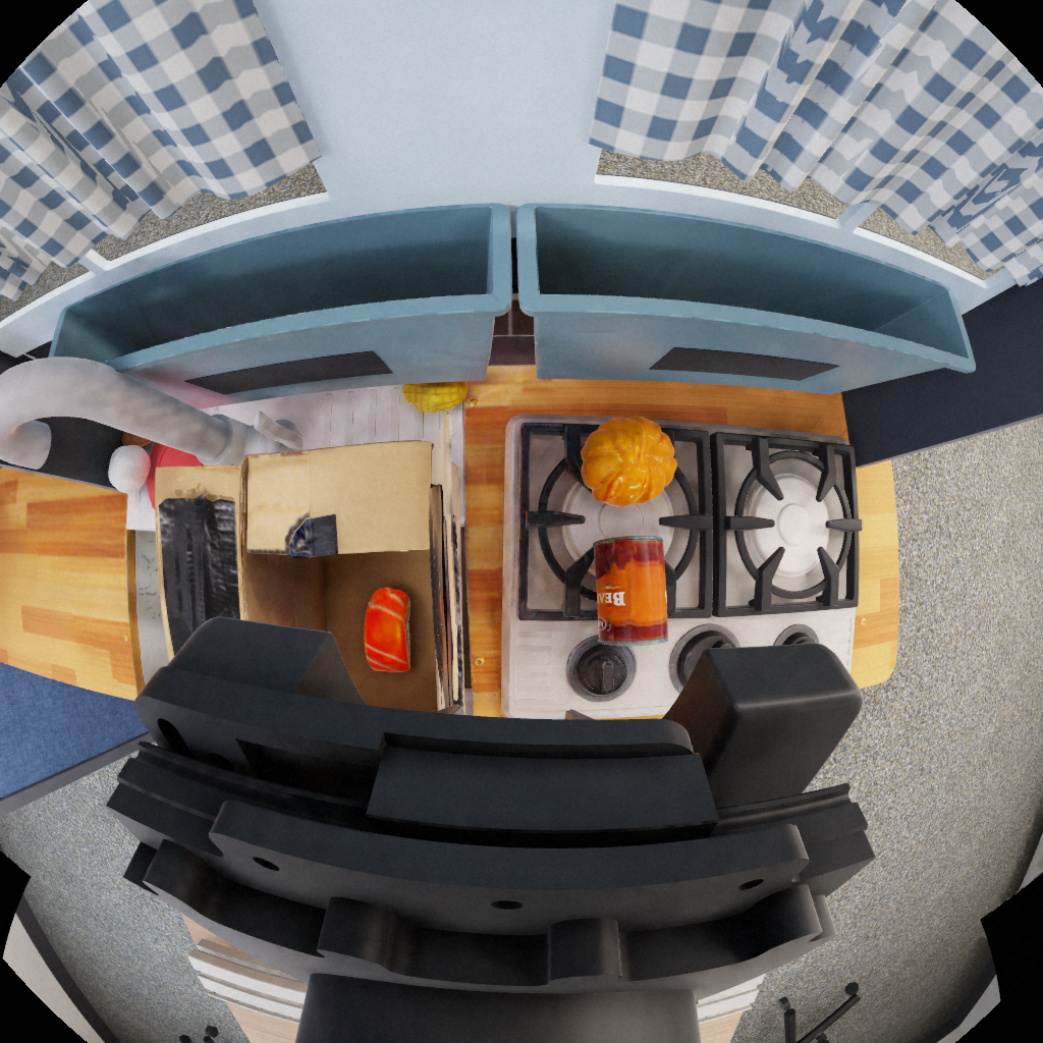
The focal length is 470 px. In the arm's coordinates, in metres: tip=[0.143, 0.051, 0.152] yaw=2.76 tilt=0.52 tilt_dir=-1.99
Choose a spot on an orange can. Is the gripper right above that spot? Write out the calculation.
Orange can: at (638, 564)
Where the gripper would land: (512, 636)
Error right in the picture ≈ 0.070 m
Error up in the picture ≈ 0.054 m
Picture right, in the arm's axes = (cos(yaw), sin(yaw)) = (cos(2.76), sin(2.76)) = (-0.928, 0.372)
Picture up, in the arm's axes = (-sin(yaw), cos(yaw)) = (-0.372, -0.928)
Move = error right * picture right + error up * picture up = 0.070 * (-0.928, 0.372) + 0.054 * (-0.372, -0.928) = (-0.085, -0.024) m
Goal = tip + move = (0.143, 0.051) + (-0.085, -0.024) = (0.058, 0.027) m
Length of the move = sqrt((-0.085)^2 + (-0.024)^2) = 0.088 m
Lined up (within 0.02 m)? 0.088 >= 0.02, so no
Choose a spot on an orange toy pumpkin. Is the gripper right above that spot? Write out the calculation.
Orange toy pumpkin: at (636, 442)
Where the gripper would land: (512, 636)
Error right in the picture ≈ 0.068 m
Error up in the picture ≈ 0.126 m
Picture right, in the arm's axes = (cos(yaw), sin(yaw)) = (cos(2.76), sin(2.76)) = (-0.928, 0.372)
Picture up, in the arm's axes = (-sin(yaw), cos(yaw)) = (-0.372, -0.928)
Move = error right * picture right + error up * picture up = 0.068 * (-0.928, 0.372) + 0.126 * (-0.372, -0.928) = (-0.110, -0.092) m
Goal = tip + move = (0.143, 0.051) + (-0.110, -0.092) = (0.033, -0.041) m
Length of the move = sqrt((-0.110)^2 + (-0.092)^2) = 0.143 m
Lined up (within 0.02 m)? 0.143 >= 0.02, so no
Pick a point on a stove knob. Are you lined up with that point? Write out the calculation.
Stove knob: at (600, 670)
Where the gripper would land: (512, 636)
Error right in the picture ≈ 0.059 m
Error up in the picture ≈ -0.019 m
Picture right, in the arm's axes = (cos(yaw), sin(yaw)) = (cos(2.76), sin(2.76)) = (-0.928, 0.372)
Picture up, in the arm's axes = (-sin(yaw), cos(yaw)) = (-0.372, -0.928)
Move = error right * picture right + error up * picture up = 0.059 * (-0.928, 0.372) + (-0.019) * (-0.372, -0.928) = (-0.048, 0.040) m
Goal = tip + move = (0.143, 0.051) + (-0.048, 0.040) = (0.095, 0.091) m
Length of the move = sqrt((-0.048)^2 + 0.040^2) = 0.062 m
Lined up (within 0.02 m)? 0.062 >= 0.02, so no
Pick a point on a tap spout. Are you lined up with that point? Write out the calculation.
Tap spout: at (47, 384)
Where the gripper would land: (512, 636)
Error right in the picture ≈ -0.207 m
Error up in the picture ≈ 0.116 m
Picture right, in the arm's axes = (cos(yaw), sin(yaw)) = (cos(2.76), sin(2.76)) = (-0.928, 0.372)
Picture up, in the arm's axes = (-sin(yaw), cos(yaw)) = (-0.372, -0.928)
Move = error right * picture right + error up * picture up = -0.207 * (-0.928, 0.372) + 0.116 * (-0.372, -0.928) = (0.149, -0.185) m
Goal = tip + move = (0.143, 0.051) + (0.149, -0.185) = (0.292, -0.134) m
Length of the move = sqrt(0.149^2 + (-0.185)^2) = 0.238 m
Lined up (within 0.02 m)? 0.238 >= 0.02, so no
